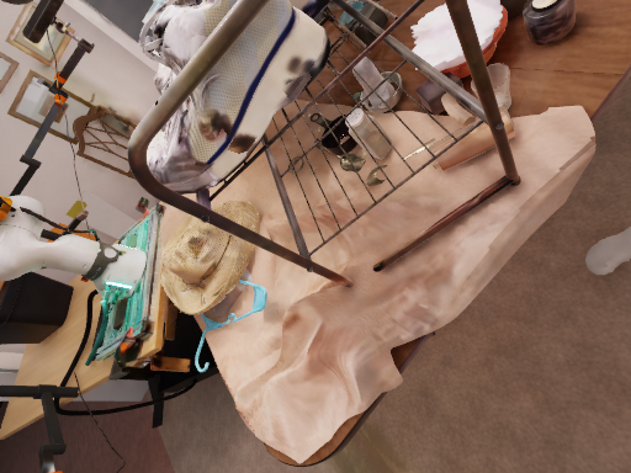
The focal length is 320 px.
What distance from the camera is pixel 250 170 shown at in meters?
0.92

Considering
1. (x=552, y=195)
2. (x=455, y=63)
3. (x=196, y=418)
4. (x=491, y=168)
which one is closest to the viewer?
(x=552, y=195)

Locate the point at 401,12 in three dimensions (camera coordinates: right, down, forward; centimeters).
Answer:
(20.7, -53.9, 77.7)

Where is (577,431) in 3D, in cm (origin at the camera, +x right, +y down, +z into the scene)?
(71.9, 53.6, 88.5)

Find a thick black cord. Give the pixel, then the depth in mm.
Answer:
(85, 335), 1221 mm

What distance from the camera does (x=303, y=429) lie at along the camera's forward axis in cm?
51.6

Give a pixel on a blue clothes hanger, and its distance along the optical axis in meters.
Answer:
(259, 295), 0.628 meters

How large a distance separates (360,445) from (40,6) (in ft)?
5.70

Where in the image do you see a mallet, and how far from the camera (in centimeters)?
[427, 91], 57.3 centimeters

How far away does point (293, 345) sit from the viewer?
0.58m

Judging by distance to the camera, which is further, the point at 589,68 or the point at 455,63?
the point at 455,63

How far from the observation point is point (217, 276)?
719 mm

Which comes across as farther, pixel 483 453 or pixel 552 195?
pixel 483 453

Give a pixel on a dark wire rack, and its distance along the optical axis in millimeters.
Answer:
[175, 91], 236 millimeters

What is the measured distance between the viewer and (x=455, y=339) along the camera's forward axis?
115.4 cm

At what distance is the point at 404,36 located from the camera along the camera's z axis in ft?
2.42

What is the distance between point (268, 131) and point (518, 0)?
630 millimetres

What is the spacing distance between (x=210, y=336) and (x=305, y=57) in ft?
2.17

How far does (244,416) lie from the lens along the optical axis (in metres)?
0.61

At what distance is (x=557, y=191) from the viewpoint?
0.44 metres

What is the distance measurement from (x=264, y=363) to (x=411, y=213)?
15.56 inches
